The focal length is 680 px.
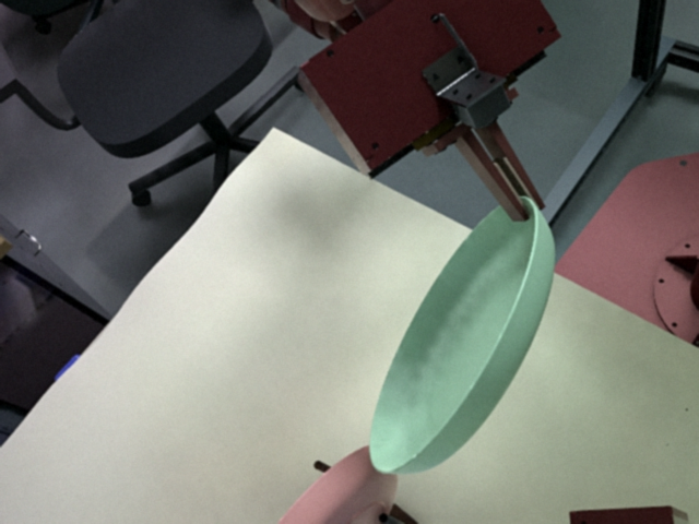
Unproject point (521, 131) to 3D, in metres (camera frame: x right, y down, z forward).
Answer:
(0.447, -0.339, 1.762)

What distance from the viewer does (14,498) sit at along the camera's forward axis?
2.604 ft

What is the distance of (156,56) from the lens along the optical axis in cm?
156.0

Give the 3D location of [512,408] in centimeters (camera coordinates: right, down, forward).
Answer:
(16.3, 14.7, 68.0)

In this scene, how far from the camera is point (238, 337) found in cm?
80.6

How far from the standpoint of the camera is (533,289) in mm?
347

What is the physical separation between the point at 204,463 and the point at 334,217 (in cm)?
32.5

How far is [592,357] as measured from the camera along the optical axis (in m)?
0.68

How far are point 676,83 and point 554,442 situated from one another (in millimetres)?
1363

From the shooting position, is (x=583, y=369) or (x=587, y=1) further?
(x=587, y=1)

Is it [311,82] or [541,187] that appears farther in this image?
[541,187]

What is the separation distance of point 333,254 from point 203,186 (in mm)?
1254

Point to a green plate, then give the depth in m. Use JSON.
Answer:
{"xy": [470, 321], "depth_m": 0.473}

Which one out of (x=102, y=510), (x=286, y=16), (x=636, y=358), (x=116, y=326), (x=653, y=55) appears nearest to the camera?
(x=636, y=358)

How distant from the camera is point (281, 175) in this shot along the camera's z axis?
89.9cm

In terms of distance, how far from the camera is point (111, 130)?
4.886 feet

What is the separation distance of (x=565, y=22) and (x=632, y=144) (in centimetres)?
45.2

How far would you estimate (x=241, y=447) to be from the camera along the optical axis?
2.437 feet
